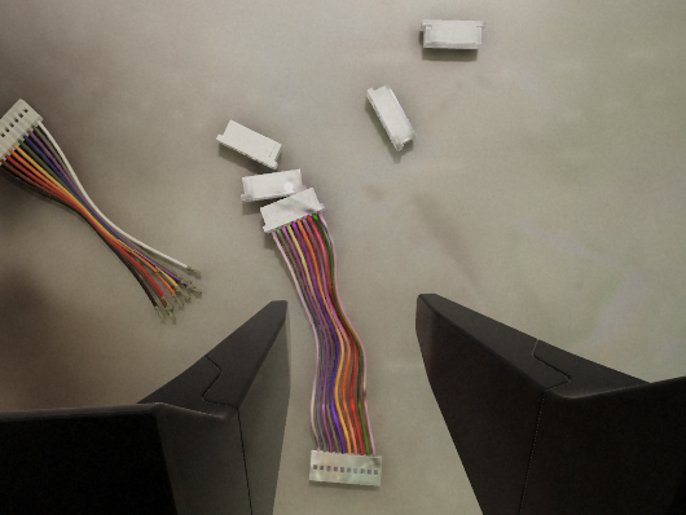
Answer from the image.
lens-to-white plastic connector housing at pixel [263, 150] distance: 16.6 cm
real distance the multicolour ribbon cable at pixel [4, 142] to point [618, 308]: 23.3 cm
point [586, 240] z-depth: 17.4 cm
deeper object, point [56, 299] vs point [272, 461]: point [56, 299]
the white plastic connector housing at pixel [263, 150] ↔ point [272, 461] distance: 11.5 cm
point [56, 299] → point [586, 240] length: 19.8 cm
